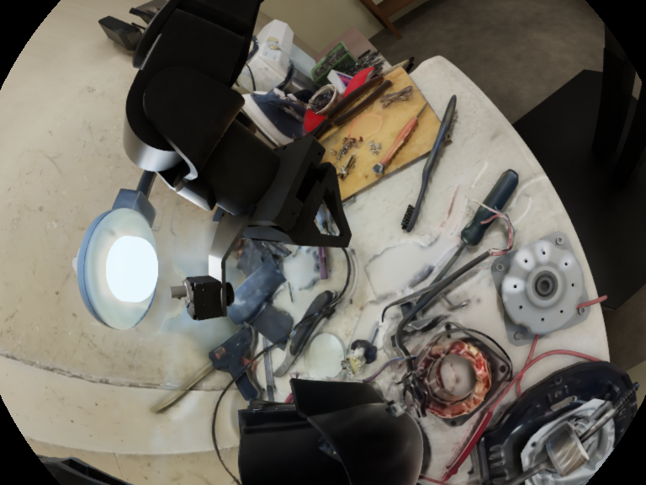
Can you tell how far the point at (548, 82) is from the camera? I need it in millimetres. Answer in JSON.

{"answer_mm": 599}

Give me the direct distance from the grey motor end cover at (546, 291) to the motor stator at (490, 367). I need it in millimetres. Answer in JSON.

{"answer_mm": 72}

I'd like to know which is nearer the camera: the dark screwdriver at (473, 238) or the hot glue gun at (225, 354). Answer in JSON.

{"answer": "dark screwdriver"}

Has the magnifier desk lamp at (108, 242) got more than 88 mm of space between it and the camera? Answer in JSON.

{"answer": true}

